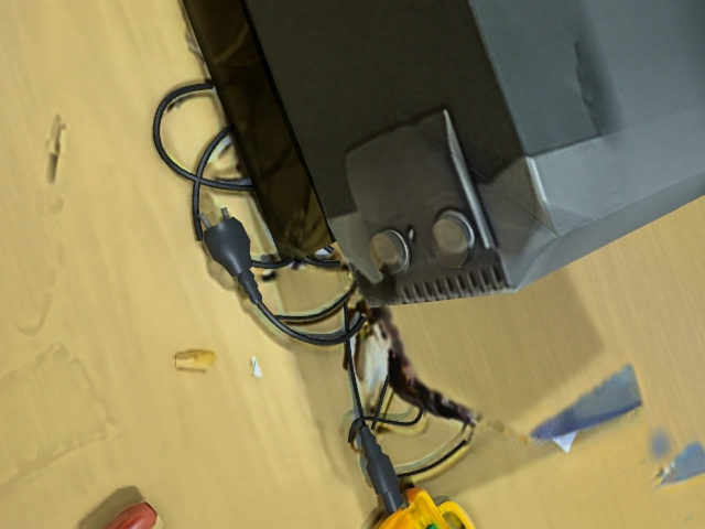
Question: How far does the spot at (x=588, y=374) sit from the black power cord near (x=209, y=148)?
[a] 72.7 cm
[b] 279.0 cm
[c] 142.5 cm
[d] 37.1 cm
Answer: d

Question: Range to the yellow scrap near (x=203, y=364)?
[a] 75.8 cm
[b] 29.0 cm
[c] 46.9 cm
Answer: c

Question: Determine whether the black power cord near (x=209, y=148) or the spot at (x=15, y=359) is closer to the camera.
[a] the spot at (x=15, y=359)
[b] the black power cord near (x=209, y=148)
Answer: a

